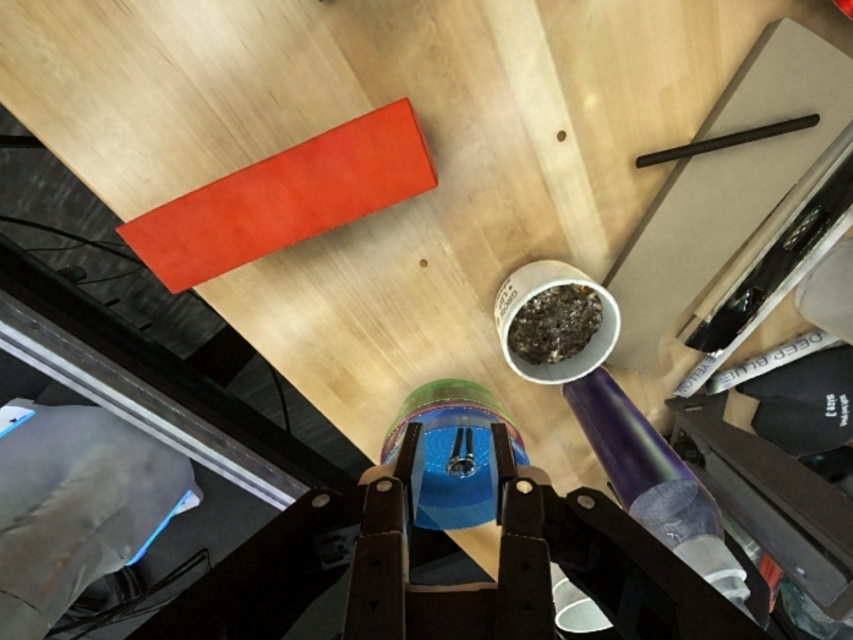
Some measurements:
<question>What's the forward offset of the purple pump bottle seen at [657, 498] from the fingertips along the tool axis, in inches?</question>
<answer>0.7 inches</answer>
<question>Along the approach direction, how far is the spot at pixel [108, 201] past the fingertips?
[A] 4.0 inches [B] 2.1 inches [C] 2.9 inches</question>
<answer>[A]</answer>
<question>Which do the jaws come closer to, the white marker seen at [732, 376] or the red arch block seen at [189, 255]?
[A] the white marker [B] the red arch block</question>
<answer>[B]</answer>
